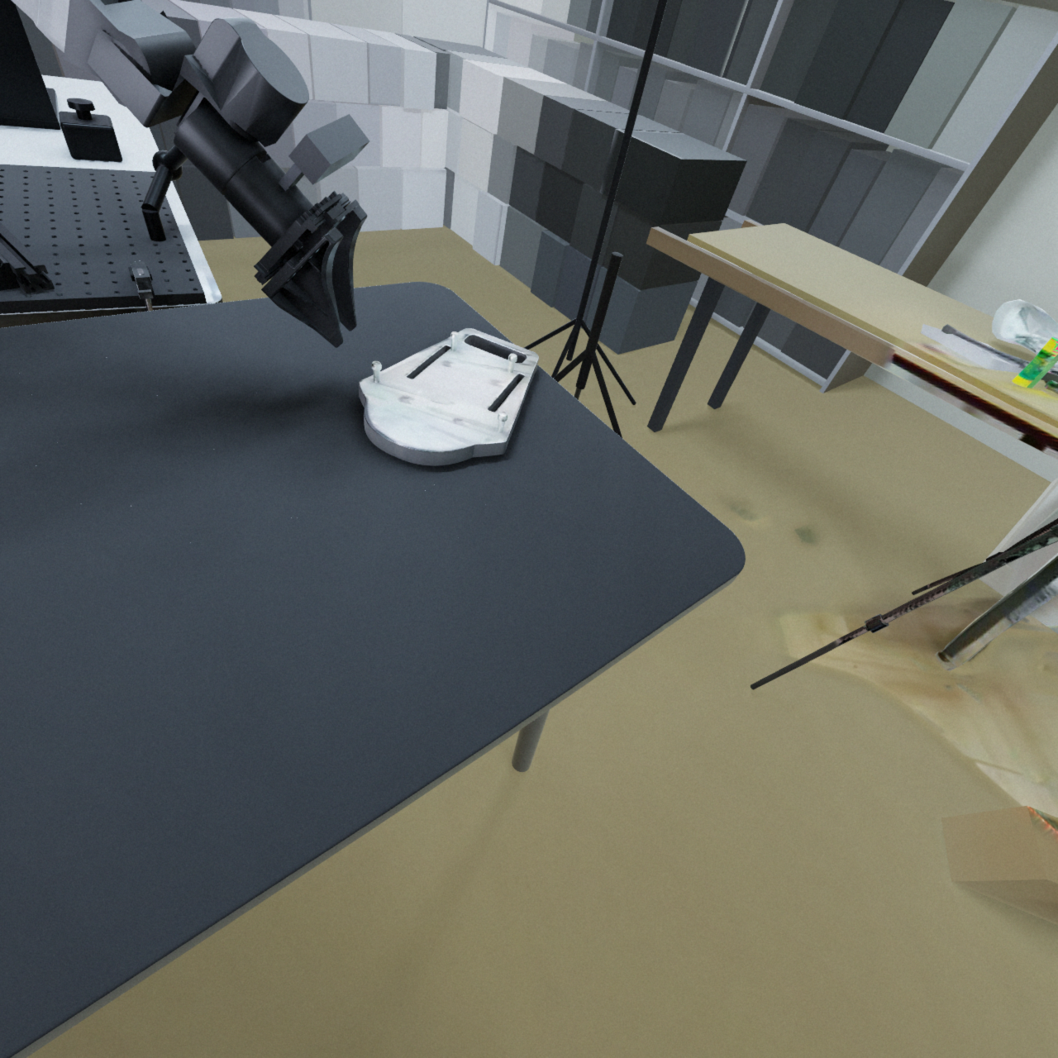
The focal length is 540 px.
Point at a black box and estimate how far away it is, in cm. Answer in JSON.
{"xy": [91, 131], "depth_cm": 98.7}
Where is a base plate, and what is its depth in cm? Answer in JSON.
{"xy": [402, 412], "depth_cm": 60.2}
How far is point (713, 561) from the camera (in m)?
0.563
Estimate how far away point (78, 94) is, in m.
1.266
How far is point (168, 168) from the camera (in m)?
0.827
